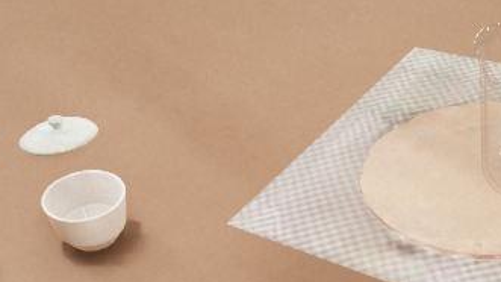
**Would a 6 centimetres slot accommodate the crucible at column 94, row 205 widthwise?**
Yep.

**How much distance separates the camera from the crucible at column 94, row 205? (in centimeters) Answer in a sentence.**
In this image, the depth of the crucible at column 94, row 205 is roughly 54.1 centimetres.

